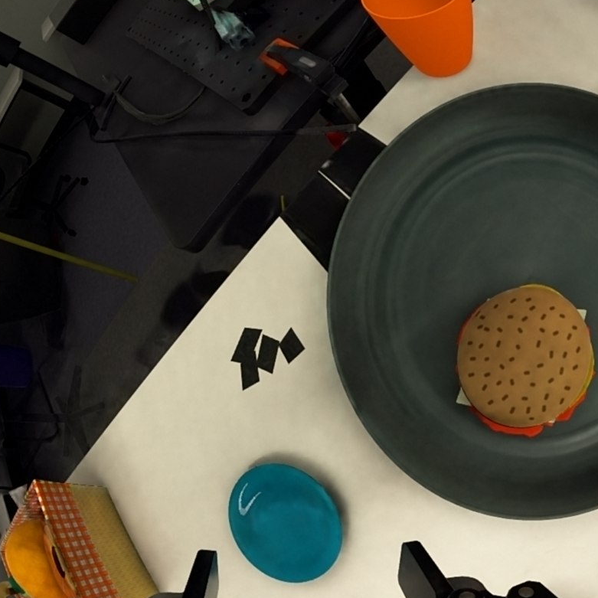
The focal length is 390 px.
Query: From the viewpoint of this shot, is the toy hamburger at (540, 366) under 33 centimeters away?
Result: yes
Query: Is the small teal saucer at (298, 520) nearer to the point the photo was taken from than pixel (576, 464)?
Result: no
Query: What distance separates pixel (182, 427) from the camera in cm?
Result: Somewhere near 33.2 centimeters.
Query: Estimate the distance that separates the orange cup at (402, 4) and the small teal saucer at (298, 520). Answer in cm.
Result: Somewhere around 40.2 centimeters.
Query: Who is nearer to the camera, pixel (211, 275) or the orange cup at (402, 4)?
Result: The orange cup at (402, 4) is nearer.
Query: how far away is pixel (561, 207) from the camera in this shot
Answer in cm.
Result: I'd estimate 19.7 centimeters.
Query: I'd like the distance from the camera to pixel (383, 576). Answer in cm.
Result: Its depth is about 21.6 centimeters.
Query: How far does pixel (230, 508) lie from the point of view of this shot in cm?
Result: The camera is 27.5 centimeters from pixel (230, 508).
